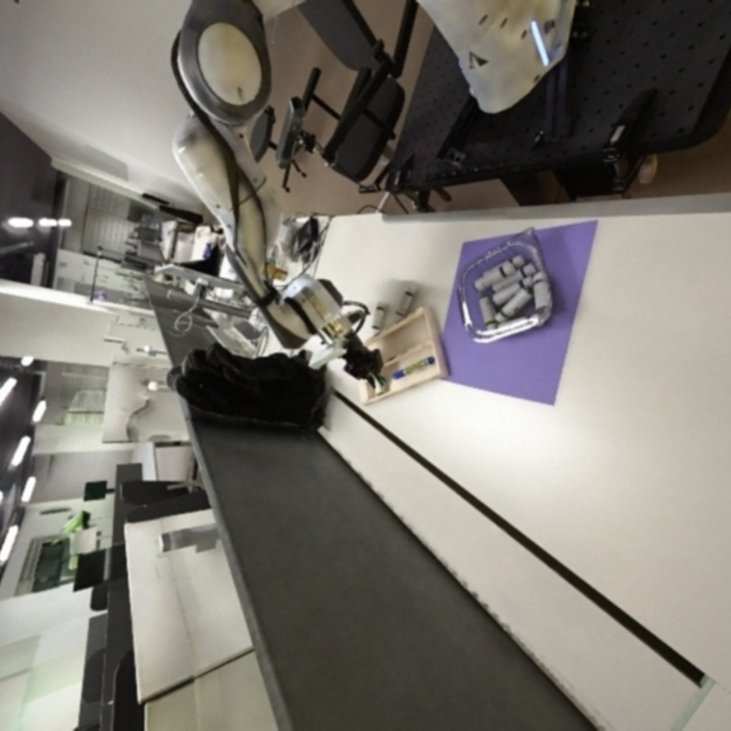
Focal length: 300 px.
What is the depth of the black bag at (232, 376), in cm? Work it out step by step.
Real span ≈ 47.7 cm
Endpoints: (176, 366), (322, 394)
Span in pixels = sqrt((322 - 176)^2 + (394 - 366)^2) = 149 px
Depth = focal length * real span / span in pixels = 300 * 47.7 / 149 = 96.0 cm
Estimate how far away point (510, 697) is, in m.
0.44
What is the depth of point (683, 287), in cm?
42.3
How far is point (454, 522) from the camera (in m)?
0.64
